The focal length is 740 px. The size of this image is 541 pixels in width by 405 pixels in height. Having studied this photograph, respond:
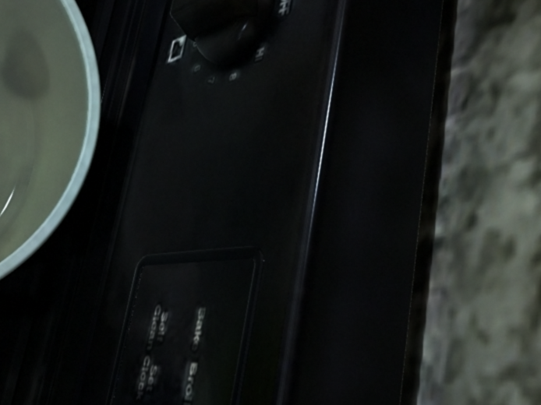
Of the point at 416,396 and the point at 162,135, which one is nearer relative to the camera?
the point at 416,396

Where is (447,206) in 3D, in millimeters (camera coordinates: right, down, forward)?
(84, 2, 356)

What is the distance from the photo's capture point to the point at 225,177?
0.333 metres

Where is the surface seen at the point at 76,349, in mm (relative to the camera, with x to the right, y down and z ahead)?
(-121, 92, 457)

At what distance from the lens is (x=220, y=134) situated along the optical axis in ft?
1.136

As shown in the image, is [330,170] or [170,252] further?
[170,252]

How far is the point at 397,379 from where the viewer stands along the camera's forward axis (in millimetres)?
299

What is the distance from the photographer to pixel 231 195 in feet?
1.068

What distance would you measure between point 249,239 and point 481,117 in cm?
13.1

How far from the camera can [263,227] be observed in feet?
0.995

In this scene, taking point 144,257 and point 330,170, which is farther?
point 144,257

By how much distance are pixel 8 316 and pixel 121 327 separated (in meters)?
0.176

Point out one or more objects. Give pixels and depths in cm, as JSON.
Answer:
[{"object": "range knob", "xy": [230, 5], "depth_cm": 34.1}]

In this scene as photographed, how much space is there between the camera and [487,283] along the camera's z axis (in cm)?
31.9

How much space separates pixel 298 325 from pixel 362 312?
0.104 feet

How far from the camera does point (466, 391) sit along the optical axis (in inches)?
12.25

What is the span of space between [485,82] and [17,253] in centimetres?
25.2

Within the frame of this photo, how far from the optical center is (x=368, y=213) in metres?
0.303
